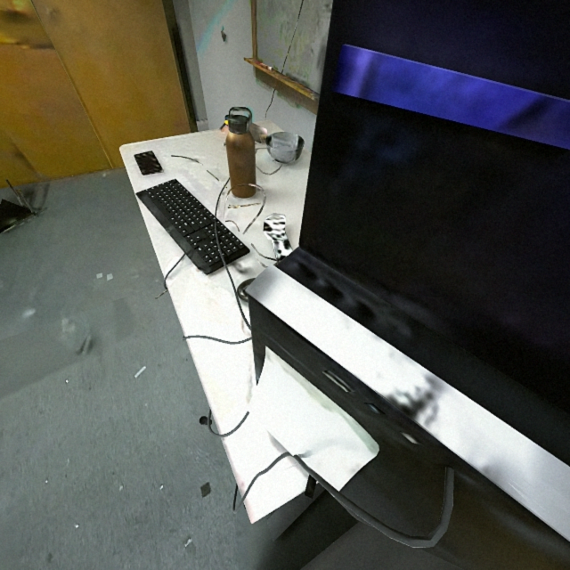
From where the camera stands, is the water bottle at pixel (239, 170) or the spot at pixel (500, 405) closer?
The spot at pixel (500, 405)
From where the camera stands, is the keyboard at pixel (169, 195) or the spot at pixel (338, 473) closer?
The spot at pixel (338, 473)
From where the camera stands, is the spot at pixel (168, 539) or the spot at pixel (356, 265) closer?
The spot at pixel (356, 265)
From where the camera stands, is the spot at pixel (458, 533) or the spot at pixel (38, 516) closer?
The spot at pixel (458, 533)
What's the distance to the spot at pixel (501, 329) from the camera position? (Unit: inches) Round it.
Roughly 3 in
